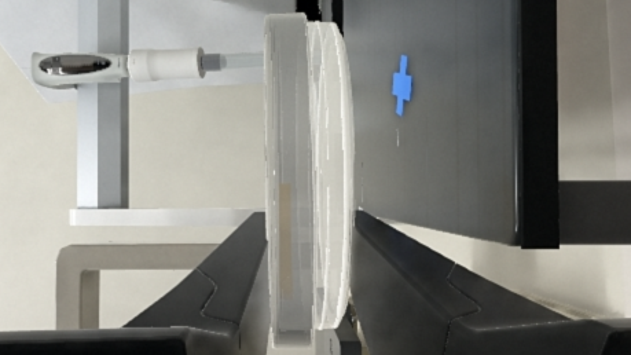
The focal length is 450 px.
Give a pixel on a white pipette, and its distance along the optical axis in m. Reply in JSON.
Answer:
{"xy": [147, 61], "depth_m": 0.377}

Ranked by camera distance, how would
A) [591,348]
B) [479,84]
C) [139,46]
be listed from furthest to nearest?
1. [139,46]
2. [479,84]
3. [591,348]

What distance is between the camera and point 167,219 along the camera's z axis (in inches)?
15.71

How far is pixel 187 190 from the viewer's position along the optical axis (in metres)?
0.895

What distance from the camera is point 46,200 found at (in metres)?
0.866

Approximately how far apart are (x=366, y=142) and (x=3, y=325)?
3.054 ft

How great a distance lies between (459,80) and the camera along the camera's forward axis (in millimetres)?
129

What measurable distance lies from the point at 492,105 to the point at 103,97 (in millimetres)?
411

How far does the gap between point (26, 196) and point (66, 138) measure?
14.4cm

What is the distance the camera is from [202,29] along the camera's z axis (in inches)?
21.35

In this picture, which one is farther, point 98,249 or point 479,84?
point 98,249

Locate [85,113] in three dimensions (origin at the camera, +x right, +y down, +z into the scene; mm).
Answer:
(-233, -64, 432)

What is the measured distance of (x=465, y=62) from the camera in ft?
0.413

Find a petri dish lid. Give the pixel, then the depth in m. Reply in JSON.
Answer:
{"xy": [299, 223], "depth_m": 0.087}

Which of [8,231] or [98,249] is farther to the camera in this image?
[8,231]

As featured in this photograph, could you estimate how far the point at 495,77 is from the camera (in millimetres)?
109

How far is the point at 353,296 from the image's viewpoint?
0.325 feet

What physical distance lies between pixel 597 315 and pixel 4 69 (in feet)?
3.495

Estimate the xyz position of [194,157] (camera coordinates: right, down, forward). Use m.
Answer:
(-0.252, -0.040, 0.904)
